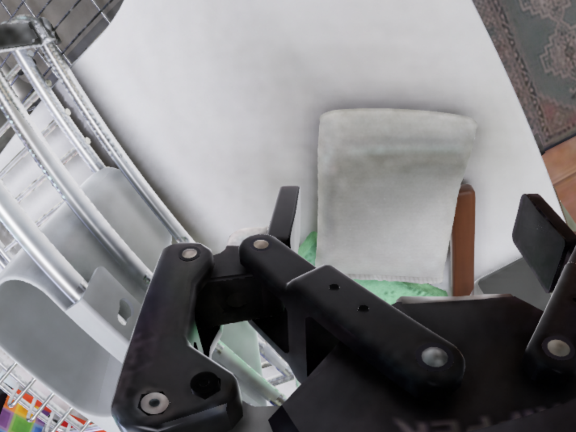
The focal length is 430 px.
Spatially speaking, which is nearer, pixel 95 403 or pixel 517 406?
pixel 517 406

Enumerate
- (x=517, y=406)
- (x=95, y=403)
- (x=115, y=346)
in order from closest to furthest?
(x=517, y=406)
(x=115, y=346)
(x=95, y=403)

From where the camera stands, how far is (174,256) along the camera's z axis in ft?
0.359

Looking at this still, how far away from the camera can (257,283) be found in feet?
0.374

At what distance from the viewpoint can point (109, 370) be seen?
0.183 m

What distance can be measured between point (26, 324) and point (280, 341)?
0.119 m

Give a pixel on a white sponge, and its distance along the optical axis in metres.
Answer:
(376, 156), 0.191 metres

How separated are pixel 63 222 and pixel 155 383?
0.116m

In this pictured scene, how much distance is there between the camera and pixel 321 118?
194mm

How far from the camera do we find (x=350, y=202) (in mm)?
205

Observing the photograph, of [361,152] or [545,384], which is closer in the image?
[545,384]

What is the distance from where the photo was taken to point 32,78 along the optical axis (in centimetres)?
19.6

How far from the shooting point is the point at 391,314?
83 millimetres

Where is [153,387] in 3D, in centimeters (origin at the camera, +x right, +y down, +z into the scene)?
(-2.5, 3.1, 7.3)

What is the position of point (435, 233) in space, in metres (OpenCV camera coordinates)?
(0.077, 0.010, 0.214)

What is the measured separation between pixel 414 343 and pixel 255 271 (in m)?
0.047

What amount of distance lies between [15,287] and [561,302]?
7.74 inches

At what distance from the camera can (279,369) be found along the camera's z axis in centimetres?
30.0
